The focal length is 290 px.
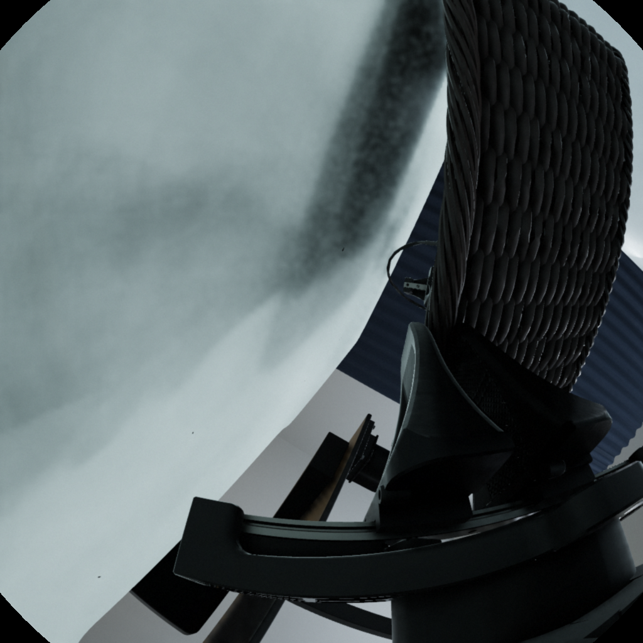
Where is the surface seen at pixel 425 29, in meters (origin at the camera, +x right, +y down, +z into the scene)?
(0.061, -0.173, 0.100)

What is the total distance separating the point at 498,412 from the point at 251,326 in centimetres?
10.0

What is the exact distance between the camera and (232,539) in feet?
0.145

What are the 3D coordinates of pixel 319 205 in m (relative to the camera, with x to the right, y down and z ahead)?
(-0.001, -0.051, 0.122)

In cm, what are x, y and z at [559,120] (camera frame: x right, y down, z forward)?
(9.6, -8.1, 6.8)

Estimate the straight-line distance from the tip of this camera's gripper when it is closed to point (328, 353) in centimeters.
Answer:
26.8

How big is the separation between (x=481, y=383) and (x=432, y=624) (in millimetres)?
75

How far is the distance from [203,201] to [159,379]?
0.176ft

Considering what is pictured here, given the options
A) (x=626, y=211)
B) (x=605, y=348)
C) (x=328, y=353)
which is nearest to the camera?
(x=626, y=211)

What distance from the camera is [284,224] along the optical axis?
0.103 m

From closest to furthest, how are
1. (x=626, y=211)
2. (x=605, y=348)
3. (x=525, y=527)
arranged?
(x=525, y=527) < (x=626, y=211) < (x=605, y=348)

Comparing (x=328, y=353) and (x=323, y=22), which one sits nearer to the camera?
(x=323, y=22)

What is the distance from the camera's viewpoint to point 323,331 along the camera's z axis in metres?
0.274

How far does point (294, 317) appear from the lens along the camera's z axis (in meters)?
0.171

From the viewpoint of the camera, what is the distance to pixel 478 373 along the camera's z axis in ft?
0.293

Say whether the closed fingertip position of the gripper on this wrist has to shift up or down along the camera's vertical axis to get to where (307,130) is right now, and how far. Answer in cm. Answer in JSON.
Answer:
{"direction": "up", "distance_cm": 7.0}

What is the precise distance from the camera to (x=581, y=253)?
9.0 centimetres

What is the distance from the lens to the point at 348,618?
0.261 meters

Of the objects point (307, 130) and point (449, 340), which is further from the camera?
point (449, 340)

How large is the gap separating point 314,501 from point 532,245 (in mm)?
613

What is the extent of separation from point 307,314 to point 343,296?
0.301 ft

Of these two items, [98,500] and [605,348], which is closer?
[98,500]

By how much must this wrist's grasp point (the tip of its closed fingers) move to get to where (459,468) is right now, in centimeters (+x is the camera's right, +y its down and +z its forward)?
(-2.2, 1.9, -7.1)

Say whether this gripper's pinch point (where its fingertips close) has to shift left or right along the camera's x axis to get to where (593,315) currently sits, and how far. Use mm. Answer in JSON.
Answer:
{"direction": "right", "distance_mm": 90}

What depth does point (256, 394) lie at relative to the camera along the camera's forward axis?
0.583ft

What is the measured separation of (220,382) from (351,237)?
13.1 centimetres

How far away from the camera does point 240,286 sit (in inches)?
3.84
